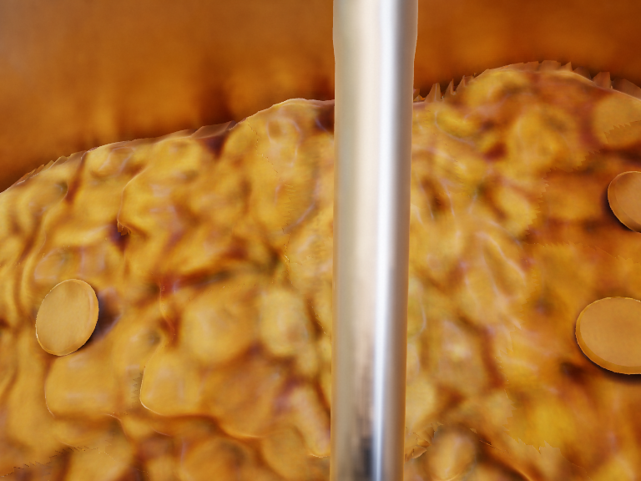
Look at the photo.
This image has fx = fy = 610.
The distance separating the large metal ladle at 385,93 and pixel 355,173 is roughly two centimetres.
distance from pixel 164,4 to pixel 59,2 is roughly four centimetres
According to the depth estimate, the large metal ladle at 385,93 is thirteen centimetres from the camera.
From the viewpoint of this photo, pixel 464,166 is twenty-three centimetres away.
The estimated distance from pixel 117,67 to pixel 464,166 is fourteen centimetres.
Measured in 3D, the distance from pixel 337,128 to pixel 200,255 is ten centimetres.
